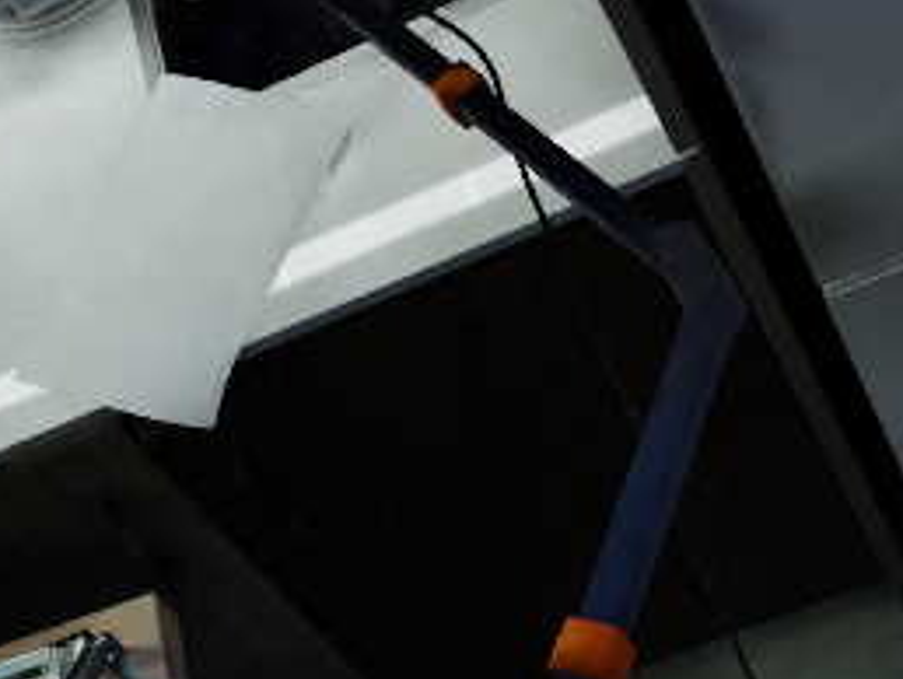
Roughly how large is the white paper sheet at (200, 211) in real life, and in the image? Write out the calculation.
Actual span: about 27.9 cm
Edges: (112, 406), (255, 91)
Span in pixels = sqrt((255 - 112)^2 + (406 - 91)^2) = 346 px
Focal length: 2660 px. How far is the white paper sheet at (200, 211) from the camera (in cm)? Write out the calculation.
Distance = focal length * actual span / span in pixels = 2660 * 27.9 / 346 = 214.5 cm
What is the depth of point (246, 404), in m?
2.066
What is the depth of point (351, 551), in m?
2.283
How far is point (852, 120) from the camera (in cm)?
182.5
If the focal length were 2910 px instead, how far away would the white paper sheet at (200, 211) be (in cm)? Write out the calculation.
Distance = focal length * actual span / span in pixels = 2910 * 27.9 / 346 = 234.7 cm
